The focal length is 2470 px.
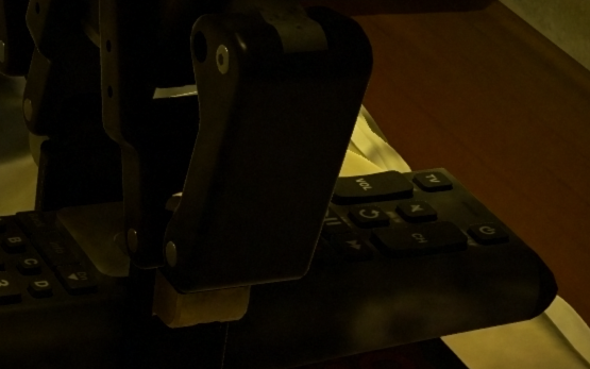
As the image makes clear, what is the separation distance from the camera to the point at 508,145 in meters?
2.410

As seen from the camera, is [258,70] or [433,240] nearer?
[258,70]

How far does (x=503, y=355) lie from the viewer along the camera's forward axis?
0.655m

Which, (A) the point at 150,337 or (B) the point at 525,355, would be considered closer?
(A) the point at 150,337

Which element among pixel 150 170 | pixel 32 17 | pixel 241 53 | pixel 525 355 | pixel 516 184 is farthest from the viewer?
pixel 516 184

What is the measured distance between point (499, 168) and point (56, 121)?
1.836 meters

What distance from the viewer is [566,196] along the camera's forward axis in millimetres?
2325

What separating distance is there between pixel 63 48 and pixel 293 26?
3.49 inches

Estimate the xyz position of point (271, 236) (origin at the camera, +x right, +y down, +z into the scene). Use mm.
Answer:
(-4, 10, 470)

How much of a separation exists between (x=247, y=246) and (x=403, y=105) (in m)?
1.992

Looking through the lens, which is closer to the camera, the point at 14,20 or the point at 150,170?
the point at 150,170

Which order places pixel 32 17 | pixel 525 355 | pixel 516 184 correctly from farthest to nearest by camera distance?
pixel 516 184 > pixel 525 355 > pixel 32 17

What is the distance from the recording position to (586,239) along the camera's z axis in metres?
2.248

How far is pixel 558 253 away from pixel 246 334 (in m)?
1.708

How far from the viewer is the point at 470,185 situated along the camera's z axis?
2313 mm

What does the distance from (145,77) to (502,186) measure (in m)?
1.853

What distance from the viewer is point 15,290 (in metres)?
0.502

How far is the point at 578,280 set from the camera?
2.172 meters

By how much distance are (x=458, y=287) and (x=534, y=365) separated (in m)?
0.116

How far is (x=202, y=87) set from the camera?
0.454 meters

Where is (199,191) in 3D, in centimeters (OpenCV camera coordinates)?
(-1.8, 0.1, 46.0)

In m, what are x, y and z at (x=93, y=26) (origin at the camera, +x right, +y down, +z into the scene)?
(-0.042, -0.033, 0.508)

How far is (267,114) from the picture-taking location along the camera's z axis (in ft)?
1.465
